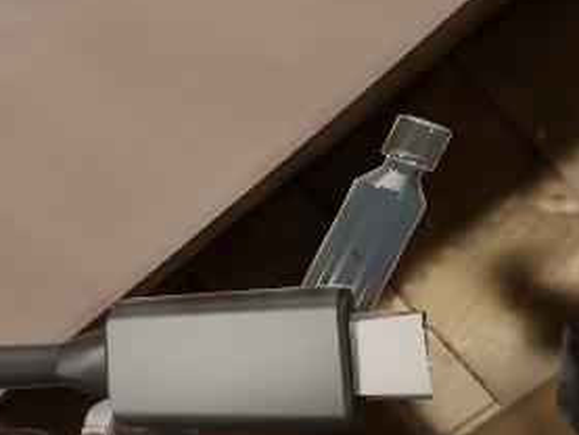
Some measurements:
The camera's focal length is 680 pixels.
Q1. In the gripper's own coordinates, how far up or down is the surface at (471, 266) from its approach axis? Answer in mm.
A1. 39 millimetres down

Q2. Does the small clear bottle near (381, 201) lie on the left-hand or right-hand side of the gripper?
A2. right

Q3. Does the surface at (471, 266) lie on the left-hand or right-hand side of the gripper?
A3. right

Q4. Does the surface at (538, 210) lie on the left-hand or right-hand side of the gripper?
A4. right

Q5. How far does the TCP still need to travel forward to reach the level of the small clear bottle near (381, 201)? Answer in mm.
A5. 139 millimetres

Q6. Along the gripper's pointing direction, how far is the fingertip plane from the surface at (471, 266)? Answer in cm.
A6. 15.1 centimetres

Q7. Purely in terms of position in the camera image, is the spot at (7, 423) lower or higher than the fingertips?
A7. lower

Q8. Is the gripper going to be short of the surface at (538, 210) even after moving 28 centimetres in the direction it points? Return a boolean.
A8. false

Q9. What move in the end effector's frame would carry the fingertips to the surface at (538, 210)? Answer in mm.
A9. 108 millimetres right / 11 millimetres down / 149 millimetres forward

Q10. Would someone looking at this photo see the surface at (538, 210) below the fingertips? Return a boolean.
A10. false

